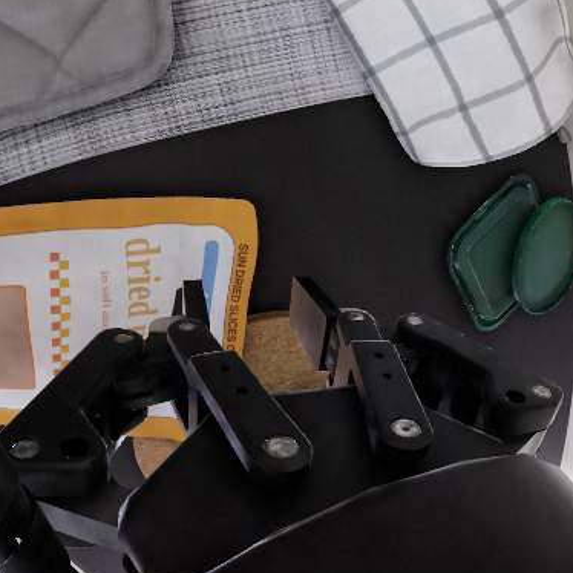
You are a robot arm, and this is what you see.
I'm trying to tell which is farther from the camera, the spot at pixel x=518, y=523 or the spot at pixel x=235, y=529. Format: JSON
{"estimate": "spot at pixel x=235, y=529"}

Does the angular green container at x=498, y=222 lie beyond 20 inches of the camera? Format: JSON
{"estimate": false}

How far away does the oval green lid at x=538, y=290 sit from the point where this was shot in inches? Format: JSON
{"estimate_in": 11.8}

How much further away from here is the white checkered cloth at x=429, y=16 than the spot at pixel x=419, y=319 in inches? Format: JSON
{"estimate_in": 1.6}

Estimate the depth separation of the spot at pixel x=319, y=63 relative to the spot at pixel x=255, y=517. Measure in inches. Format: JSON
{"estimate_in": 5.6}

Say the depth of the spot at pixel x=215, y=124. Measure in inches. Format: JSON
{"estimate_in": 8.2}

